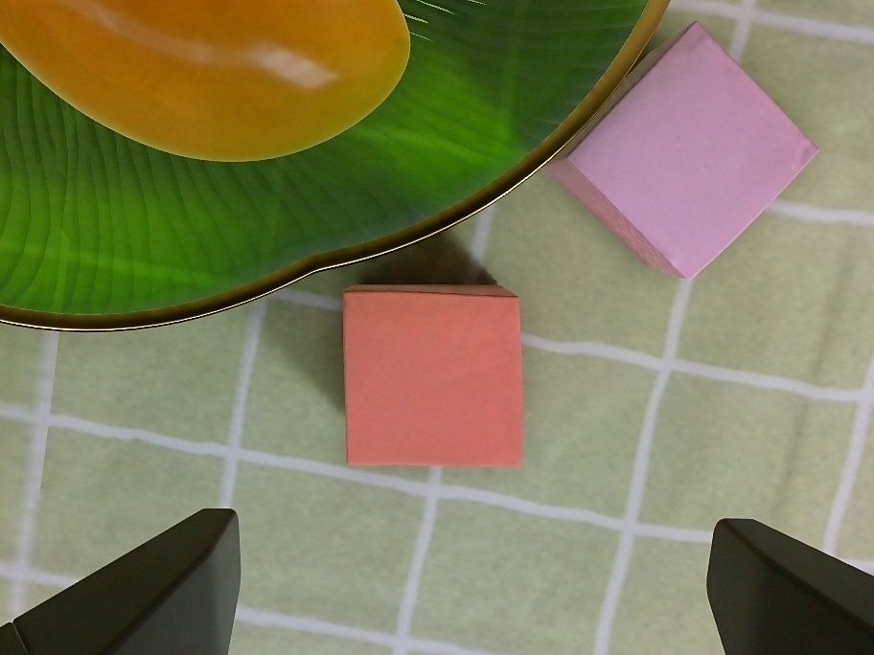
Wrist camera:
(1) Homework: in the wrist camera image, how far above or below the gripper axis is the pink block at (707, 181)?
A) down: 4 centimetres B) up: 4 centimetres
Solution: B
(2) Relative to my fingertips, how far to the side is the spot at pixel (318, 342)?
A) right: 3 centimetres B) left: 3 centimetres
Solution: B
(3) Give the distance from the end effector fingertips to the red block at (418, 383).
A) 7 centimetres B) 16 centimetres C) 4 centimetres D) 10 centimetres
Solution: A
